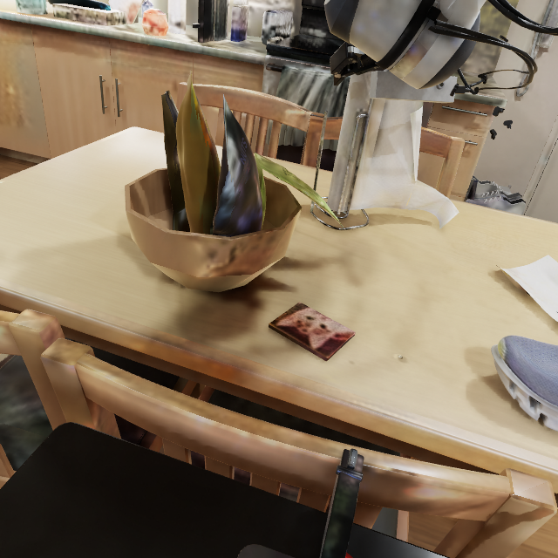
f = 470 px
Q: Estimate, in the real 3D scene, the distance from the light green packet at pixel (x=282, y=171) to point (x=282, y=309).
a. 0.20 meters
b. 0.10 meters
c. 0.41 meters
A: a
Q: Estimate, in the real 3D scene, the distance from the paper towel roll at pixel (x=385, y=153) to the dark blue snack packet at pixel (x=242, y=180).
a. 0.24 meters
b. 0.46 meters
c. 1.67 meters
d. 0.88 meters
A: b
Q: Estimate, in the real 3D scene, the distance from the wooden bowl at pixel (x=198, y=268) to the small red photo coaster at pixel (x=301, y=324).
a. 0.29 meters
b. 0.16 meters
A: b
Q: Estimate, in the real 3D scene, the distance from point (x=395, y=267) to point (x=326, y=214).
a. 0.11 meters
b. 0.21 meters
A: b
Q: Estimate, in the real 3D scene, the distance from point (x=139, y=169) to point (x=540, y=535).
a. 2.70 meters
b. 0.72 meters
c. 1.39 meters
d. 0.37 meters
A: c
